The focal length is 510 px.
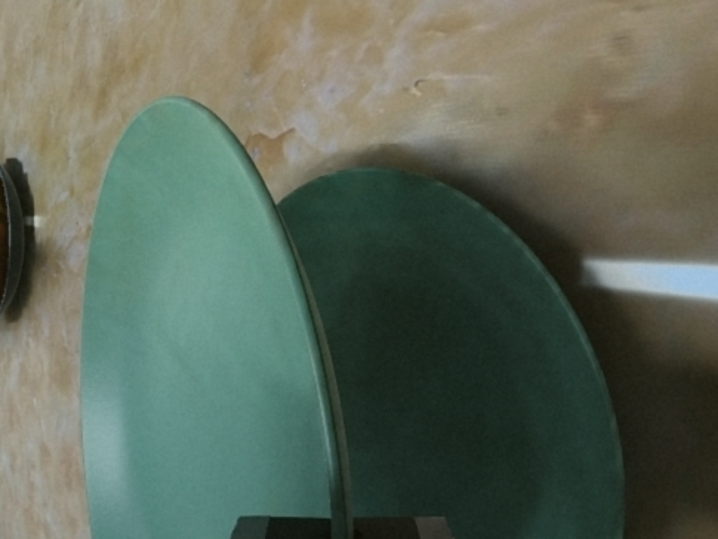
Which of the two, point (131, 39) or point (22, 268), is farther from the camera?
point (22, 268)

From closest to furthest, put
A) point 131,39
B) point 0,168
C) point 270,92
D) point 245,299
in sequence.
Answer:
point 245,299 < point 270,92 < point 131,39 < point 0,168

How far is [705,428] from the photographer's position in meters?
0.138

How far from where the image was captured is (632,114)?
0.147m

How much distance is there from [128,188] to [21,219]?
403 millimetres

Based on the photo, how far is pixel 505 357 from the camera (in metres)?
0.159

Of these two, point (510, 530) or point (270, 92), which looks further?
point (270, 92)

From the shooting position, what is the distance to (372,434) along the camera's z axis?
0.646 feet

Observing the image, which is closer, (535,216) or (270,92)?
(535,216)

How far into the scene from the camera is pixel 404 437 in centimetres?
18.7

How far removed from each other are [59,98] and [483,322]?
0.435 metres

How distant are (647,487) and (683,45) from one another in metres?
0.121

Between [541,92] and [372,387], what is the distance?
119mm

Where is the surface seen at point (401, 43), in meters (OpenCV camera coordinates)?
(0.017, -0.088, 0.198)

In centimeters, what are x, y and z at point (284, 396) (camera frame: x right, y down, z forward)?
(-1.7, 2.8, 11.4)

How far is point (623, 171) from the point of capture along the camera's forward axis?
149 millimetres

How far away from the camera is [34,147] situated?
0.475 meters

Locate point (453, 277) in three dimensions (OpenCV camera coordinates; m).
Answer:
(0.031, 0.003, 0.170)

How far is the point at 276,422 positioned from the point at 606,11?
14.7 cm

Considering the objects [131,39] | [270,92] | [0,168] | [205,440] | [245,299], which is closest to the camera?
[245,299]

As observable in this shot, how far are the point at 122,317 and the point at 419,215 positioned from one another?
122mm

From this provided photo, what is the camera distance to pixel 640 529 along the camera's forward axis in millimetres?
148

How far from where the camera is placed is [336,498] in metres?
0.069
